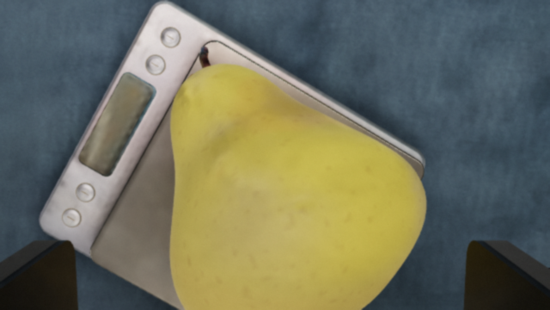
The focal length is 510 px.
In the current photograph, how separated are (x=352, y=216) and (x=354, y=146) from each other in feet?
0.07

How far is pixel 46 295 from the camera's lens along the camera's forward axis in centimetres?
9.7

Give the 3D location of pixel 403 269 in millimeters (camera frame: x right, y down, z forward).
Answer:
(55, 49, 219)

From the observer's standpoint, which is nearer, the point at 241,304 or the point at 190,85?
the point at 241,304

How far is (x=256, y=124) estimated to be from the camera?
14.3cm

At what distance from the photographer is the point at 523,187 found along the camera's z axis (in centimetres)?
21.4

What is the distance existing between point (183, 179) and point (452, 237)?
126 mm

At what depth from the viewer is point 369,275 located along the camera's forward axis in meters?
0.13

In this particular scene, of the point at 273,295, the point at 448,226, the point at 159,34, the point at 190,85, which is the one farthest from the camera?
the point at 448,226

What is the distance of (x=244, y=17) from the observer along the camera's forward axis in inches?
8.10

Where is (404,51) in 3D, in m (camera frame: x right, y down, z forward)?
(0.053, -0.042, 0.207)

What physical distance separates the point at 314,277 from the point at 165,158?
0.09 m

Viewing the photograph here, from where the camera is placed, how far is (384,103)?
0.21 m

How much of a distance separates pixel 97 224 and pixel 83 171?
0.072 feet

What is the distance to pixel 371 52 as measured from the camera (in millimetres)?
207

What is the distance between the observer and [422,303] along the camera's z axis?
0.726 feet

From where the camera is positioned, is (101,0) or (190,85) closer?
(190,85)

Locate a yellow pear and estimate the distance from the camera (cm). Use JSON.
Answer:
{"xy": [247, 176], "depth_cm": 13.0}
